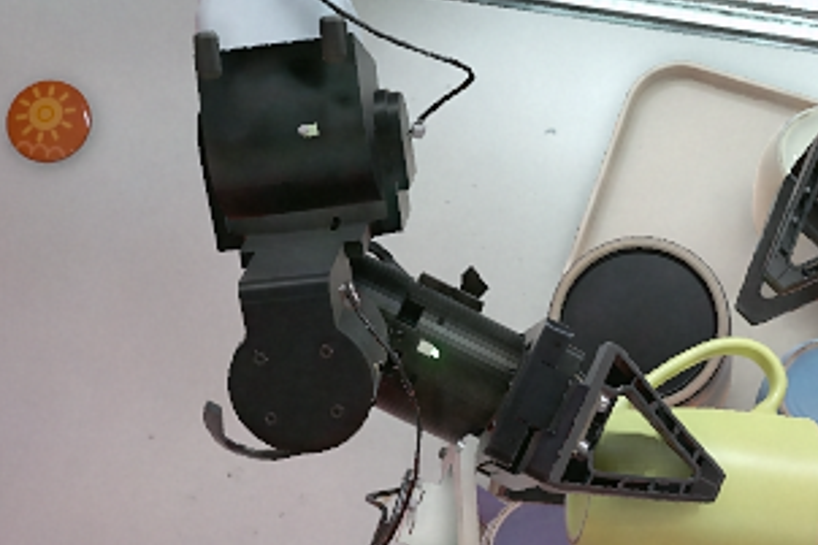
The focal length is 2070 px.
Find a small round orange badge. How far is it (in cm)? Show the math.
Location: (55, 117)
Edges: (18, 151), (78, 92)
Span in pixels = √((78 − 18)² + (151 − 92)²) = 84 px
Real span ≈ 5.3 cm
Depth = focal length × real span ÷ span in pixels = 2070 × 5.3 ÷ 84 = 130.6 cm
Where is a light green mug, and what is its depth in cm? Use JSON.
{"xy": [786, 500], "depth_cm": 90.2}
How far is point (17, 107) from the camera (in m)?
1.30
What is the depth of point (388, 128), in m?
0.85
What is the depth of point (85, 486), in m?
1.27
